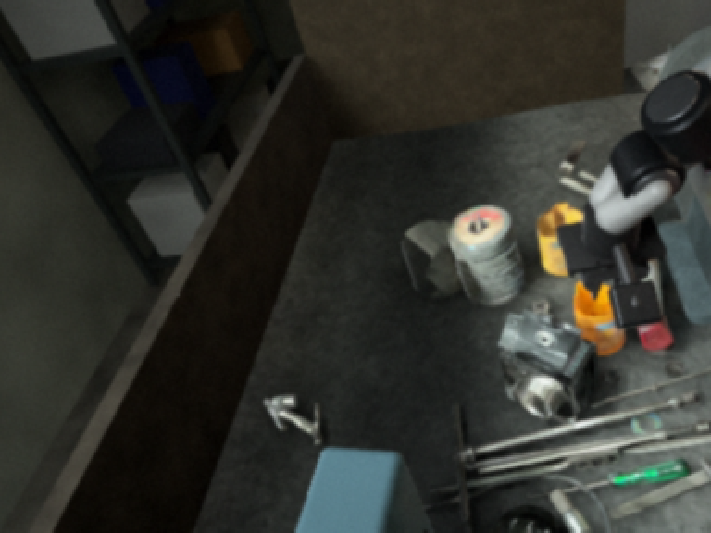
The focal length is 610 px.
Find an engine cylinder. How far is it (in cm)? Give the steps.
Position in the image: (539, 372)
Edge pixels: (530, 414), (563, 322)
Size in the image = sqrt((563 - 530)^2 + (414 - 322)^2) = 98 px
Real size ≈ 12.3 cm
Distance from the camera = focal length * real size / size in the image = 610 * 12.3 / 98 = 76.6 cm
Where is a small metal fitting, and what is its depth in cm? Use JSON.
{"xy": [287, 400], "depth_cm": 84.7}
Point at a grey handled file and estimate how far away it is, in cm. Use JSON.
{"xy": [626, 509], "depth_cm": 64.8}
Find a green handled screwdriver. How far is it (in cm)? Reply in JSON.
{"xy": [654, 472], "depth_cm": 65.5}
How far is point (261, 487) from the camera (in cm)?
77.6
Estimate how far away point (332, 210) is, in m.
1.21
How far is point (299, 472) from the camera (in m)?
0.78
